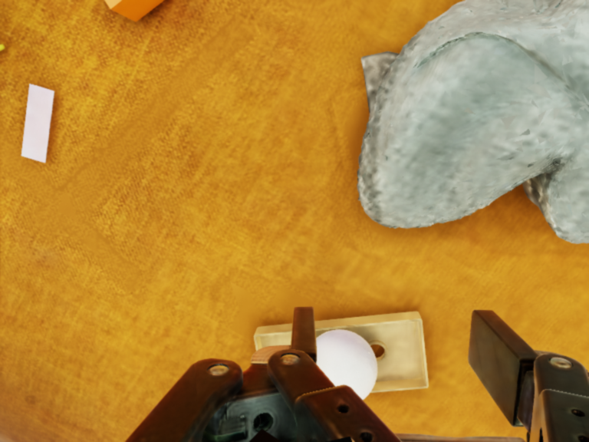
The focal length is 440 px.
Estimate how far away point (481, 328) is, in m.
0.150
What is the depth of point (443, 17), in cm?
16.7
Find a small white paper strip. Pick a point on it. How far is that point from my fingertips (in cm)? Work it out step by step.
Where the fingertips would meet: pixel (386, 329), depth ≈ 16.5 cm
Small white paper strip: pixel (41, 135), depth ≈ 22.5 cm
Ahead = object depth − fingertip depth = 22.5 − 16.5 = 6.0 cm
Right of the fingertips ≈ -16.4 cm
Down from the fingertips ≈ -8.5 cm
Straight-line distance = √(ahead² + right² + down²) = √(6.0² + (-16.4)² + (-8.5)²) = 19.4 cm
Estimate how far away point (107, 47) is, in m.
0.216
